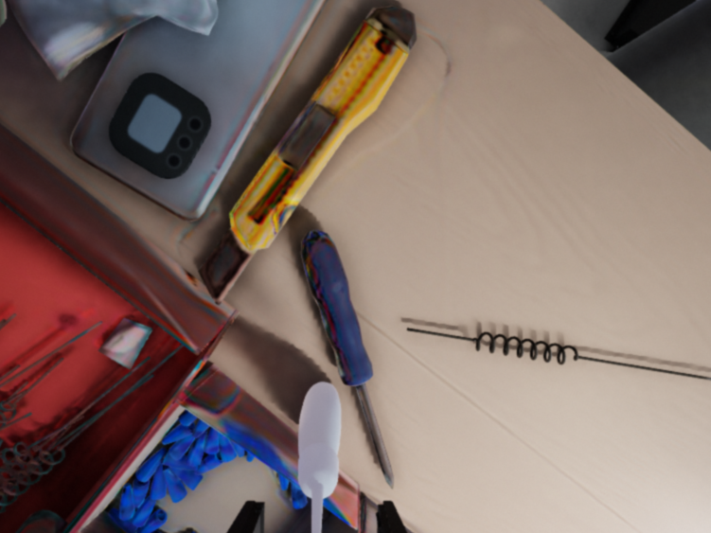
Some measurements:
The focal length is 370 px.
Which way is the blue-handled screwdriver from the gripper, left or right?
Answer:
Right.
Shift the hand to face the black spring wire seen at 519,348: how much over and up or down in m?
Answer:
0.113 metres to the right and 0.061 metres up.
Is the yellow utility knife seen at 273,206 leftwards compared to the claw? Return a boolean.
Answer:
True
What vertical jog, in the tool frame, puts the fingertips in line with the white glue bottle seen at 326,420 in m?
Answer:
0.029 metres up.
If the jaws kept going straight ahead, would they pass within 0.02 metres of the spot at pixel 308,523? Return a boolean.
Answer:
False
How far is the yellow utility knife displaced vertically from the end effector's aim, in the end effector frame in m?
Answer:
0.137 metres up.
